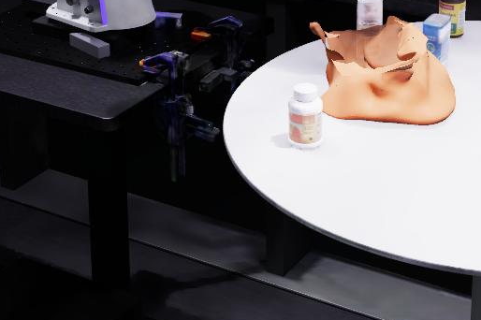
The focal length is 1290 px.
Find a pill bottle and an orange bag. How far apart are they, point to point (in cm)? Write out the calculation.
Pill bottle: at (300, 136), depth ≈ 208.4 cm
Orange bag: at (384, 75), depth ≈ 214.5 cm
Difference in the image plane ≈ 17.4 cm
Depth difference = 214.5 - 208.4 = 6.1 cm
Total distance = √(difference in the image plane² + depth difference²) = √(17.4² + 6.1²) = 18.4 cm
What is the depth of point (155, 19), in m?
2.611
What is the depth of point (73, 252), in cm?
381.3
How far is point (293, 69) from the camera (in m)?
2.387
